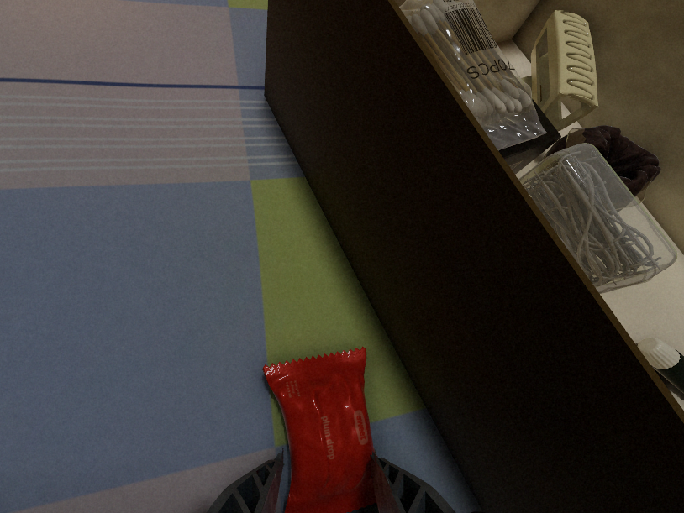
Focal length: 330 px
<question>Checking: how far is the red wrapped snack at column 317, row 437 from the spot at pixel column 439, row 445? Tell me briefly.</question>
<answer>Straight line: 73 millimeters.</answer>
<question>I'd like the distance from the camera to the spot at pixel column 539, row 415. Answer in a sentence.</question>
<answer>I'd say 107 millimeters.</answer>
<question>Hey, which is nearer the camera, the spot at pixel column 464, row 167 or the red wrapped snack at column 317, row 437? Tell me briefly.</question>
<answer>Closer: the spot at pixel column 464, row 167</answer>
